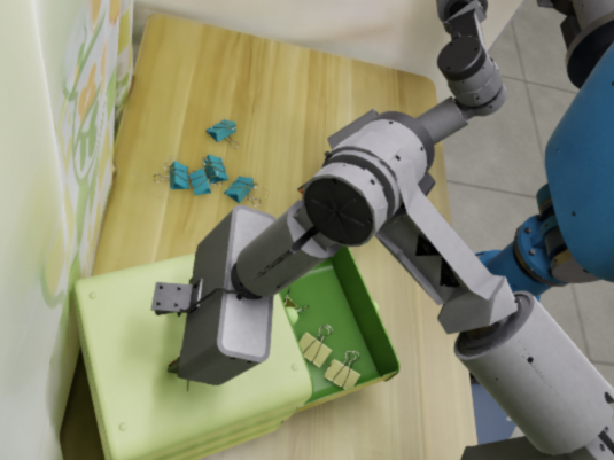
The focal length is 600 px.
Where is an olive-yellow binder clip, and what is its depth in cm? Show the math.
Position in the image: (347, 375)
Opposite edges: (336, 385), (355, 351)
Size in pixels = √((355 − 336)² + (385 − 351)²) = 39 px
Real size ≈ 5.5 cm
Depth = focal length × real size ÷ size in pixels = 600 × 5.5 ÷ 39 = 84.6 cm
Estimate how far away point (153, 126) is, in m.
1.029
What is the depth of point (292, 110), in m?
1.132
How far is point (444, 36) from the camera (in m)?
1.254
